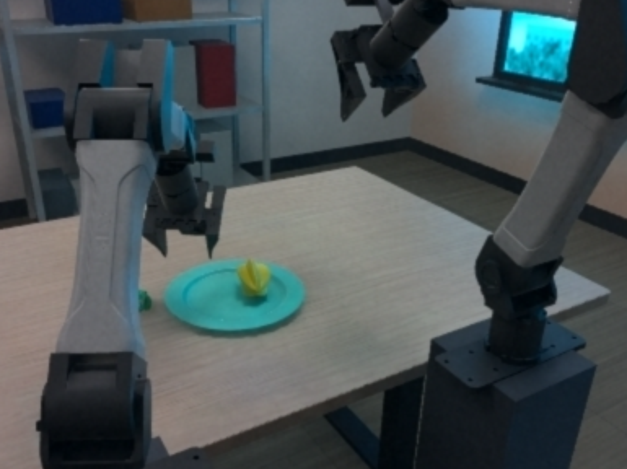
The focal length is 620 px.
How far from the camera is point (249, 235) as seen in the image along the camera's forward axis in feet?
4.408

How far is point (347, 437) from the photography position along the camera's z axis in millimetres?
1792

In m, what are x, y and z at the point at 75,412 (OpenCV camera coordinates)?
(-0.186, 0.140, 0.477)

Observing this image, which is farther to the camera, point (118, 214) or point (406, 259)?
point (406, 259)

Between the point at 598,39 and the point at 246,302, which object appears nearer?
the point at 598,39

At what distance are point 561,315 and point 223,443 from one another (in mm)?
641

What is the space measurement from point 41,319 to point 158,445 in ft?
1.672

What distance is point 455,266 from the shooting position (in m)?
1.233

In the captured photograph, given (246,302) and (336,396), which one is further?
(246,302)

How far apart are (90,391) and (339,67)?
0.582 metres

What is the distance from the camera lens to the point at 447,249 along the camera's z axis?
1.300m

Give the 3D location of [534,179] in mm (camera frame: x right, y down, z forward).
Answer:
(235, -58, 665)

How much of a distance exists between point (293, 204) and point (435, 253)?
395 millimetres

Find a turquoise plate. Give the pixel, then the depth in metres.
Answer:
(219, 302), 1.070 metres

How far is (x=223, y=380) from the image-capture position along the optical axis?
0.887m

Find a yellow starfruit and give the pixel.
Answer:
(251, 272)

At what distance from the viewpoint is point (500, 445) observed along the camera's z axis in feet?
2.369

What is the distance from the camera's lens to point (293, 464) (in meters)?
1.730

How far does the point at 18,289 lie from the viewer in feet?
3.633
